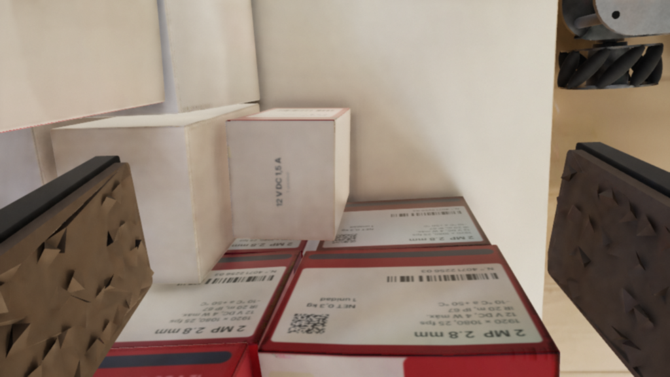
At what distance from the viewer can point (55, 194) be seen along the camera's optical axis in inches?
2.42

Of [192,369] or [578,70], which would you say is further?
[578,70]

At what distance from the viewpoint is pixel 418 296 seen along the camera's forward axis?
0.610ft

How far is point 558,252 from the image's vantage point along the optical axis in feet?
0.267

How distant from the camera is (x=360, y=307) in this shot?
0.181m

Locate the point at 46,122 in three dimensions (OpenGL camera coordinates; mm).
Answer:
(-79, 18, -124)

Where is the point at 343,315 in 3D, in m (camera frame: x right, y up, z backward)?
(0.003, -0.050, -0.177)

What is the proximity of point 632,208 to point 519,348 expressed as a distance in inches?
3.87

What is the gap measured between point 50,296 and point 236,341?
117 millimetres

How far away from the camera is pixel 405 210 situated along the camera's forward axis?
0.997 ft

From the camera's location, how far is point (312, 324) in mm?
172

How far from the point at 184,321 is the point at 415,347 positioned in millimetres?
94

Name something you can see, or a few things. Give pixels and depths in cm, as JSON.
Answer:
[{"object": "small white box", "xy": [284, 172], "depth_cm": 22.8}]

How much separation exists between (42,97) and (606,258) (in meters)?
0.136

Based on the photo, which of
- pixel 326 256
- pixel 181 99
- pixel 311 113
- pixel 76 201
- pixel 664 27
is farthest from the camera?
pixel 664 27

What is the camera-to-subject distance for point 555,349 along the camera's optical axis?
14.2cm

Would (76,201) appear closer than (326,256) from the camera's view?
Yes

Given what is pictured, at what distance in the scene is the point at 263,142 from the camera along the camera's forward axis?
224 millimetres
